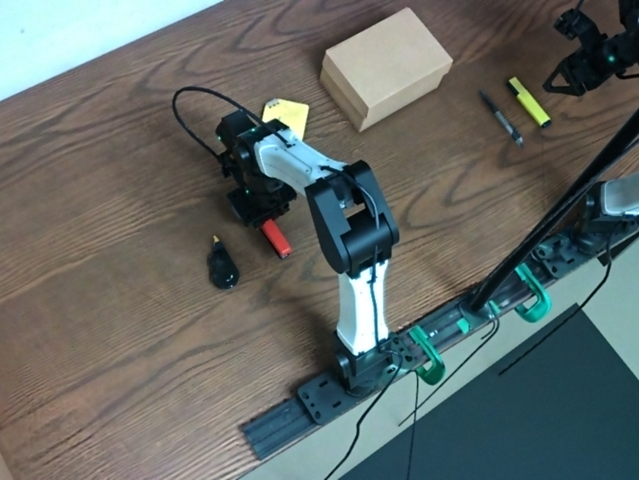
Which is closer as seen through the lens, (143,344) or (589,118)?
(143,344)

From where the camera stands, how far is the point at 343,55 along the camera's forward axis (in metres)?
1.745

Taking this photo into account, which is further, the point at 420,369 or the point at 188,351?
the point at 420,369

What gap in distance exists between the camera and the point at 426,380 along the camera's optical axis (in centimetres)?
170.5

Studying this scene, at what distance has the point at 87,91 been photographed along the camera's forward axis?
1.759 meters

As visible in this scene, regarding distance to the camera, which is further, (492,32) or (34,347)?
(492,32)

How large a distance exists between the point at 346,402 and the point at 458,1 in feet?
2.892

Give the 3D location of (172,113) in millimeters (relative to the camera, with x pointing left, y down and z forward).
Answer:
(273, -235, 1765)

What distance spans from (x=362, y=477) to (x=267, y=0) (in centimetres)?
113.3

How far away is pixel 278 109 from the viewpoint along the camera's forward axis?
1.785 m

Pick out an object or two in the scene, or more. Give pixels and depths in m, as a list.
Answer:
- black correction tape [222,261]: 1.649 m
- pen [490,103]: 1.855 m
- cardboard box [403,46]: 1.771 m

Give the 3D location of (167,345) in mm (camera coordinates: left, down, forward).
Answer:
(255, 177, 1594)

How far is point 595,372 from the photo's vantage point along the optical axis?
2.476 meters

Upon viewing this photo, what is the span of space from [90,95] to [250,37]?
331 mm

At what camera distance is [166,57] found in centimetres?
181.0

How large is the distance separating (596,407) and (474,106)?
97.8 cm

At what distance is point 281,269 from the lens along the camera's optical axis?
1675 millimetres

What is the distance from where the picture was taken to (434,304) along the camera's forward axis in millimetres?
1690
